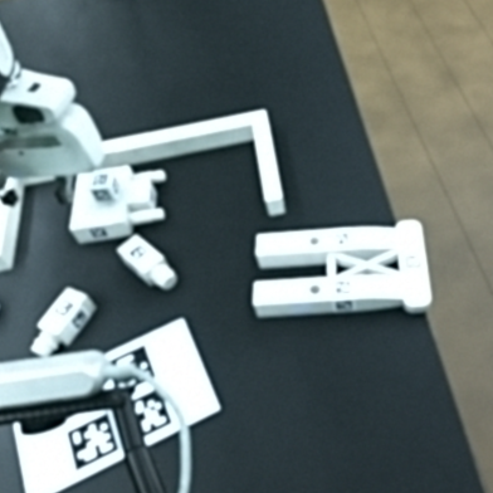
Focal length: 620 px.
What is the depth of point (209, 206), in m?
0.855
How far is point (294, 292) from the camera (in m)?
0.724
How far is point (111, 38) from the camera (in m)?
1.115
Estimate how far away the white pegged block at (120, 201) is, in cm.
80.7
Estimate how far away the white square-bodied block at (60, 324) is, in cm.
68.6
